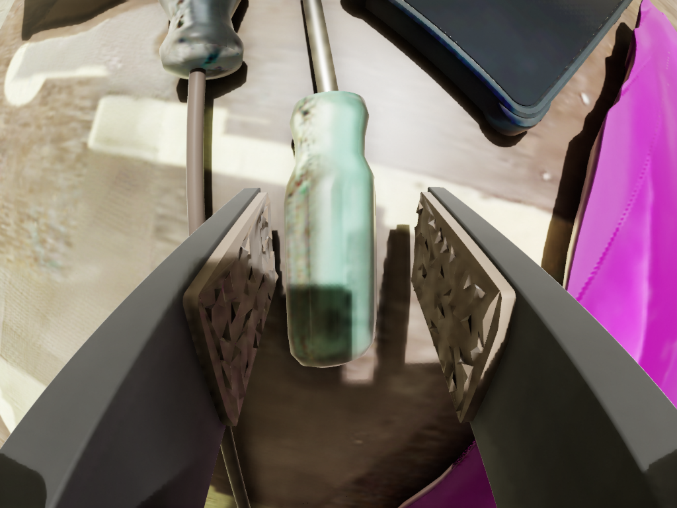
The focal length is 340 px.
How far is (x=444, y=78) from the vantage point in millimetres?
102

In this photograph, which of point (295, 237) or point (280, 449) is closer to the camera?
point (295, 237)

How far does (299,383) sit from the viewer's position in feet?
0.368

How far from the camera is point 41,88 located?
10.0cm

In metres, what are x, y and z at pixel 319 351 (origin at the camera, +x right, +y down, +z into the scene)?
(-0.005, 0.026, 0.089)

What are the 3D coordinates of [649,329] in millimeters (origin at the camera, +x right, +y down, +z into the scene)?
(119, 29, 91)

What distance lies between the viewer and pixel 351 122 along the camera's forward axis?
0.088 metres

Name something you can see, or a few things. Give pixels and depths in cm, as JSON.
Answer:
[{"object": "green handled screwdriver", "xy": [345, 204], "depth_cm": 8.9}]

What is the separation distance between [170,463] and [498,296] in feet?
0.137

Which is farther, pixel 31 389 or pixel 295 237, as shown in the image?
pixel 31 389

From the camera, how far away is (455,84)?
0.335 ft

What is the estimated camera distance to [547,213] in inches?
4.19

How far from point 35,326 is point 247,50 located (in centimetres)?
14.9

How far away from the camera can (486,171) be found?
0.345ft

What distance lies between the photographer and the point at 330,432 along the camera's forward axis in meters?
0.114

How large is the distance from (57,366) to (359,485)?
142mm

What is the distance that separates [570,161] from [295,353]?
117 mm

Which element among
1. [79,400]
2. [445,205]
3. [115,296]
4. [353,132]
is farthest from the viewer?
[115,296]
